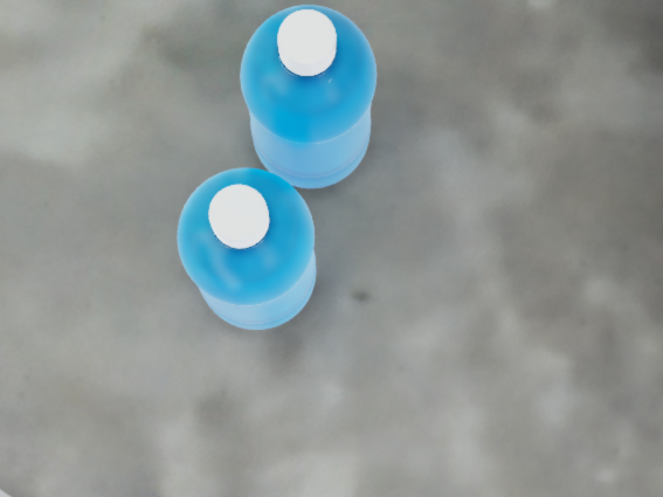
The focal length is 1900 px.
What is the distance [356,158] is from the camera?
121.1 cm

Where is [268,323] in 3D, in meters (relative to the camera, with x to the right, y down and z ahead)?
(-0.040, 0.047, 1.198)

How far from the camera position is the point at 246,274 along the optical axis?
1024 millimetres

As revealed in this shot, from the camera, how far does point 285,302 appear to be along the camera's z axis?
3.711ft

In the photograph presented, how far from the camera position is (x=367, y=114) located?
1124 mm

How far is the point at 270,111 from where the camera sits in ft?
3.45

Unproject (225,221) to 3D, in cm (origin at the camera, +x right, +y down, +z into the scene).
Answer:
(-5.5, -1.4, 97.9)

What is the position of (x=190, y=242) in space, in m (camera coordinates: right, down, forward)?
(-0.077, -0.003, 1.033)

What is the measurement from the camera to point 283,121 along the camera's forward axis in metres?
1.05

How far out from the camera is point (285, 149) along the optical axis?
1.12 m

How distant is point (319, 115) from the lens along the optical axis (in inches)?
41.10

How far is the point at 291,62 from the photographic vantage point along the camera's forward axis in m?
0.99
